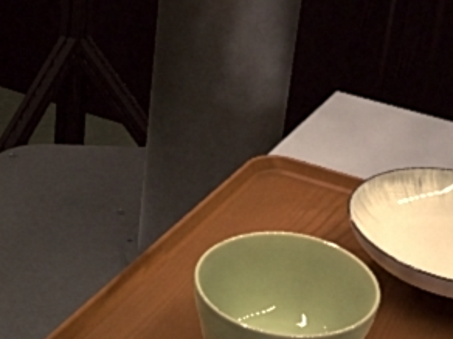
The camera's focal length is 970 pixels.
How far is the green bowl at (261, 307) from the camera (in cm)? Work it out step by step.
True span: about 11.6 cm
Edge pixels: (197, 309), (376, 309)
Apparent span = 376 - 197 = 179 px
Depth = focal length * true span / apparent span = 970 * 11.6 / 179 = 62.9 cm
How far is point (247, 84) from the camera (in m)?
1.044
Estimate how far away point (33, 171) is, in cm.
134.9
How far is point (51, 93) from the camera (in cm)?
199.8
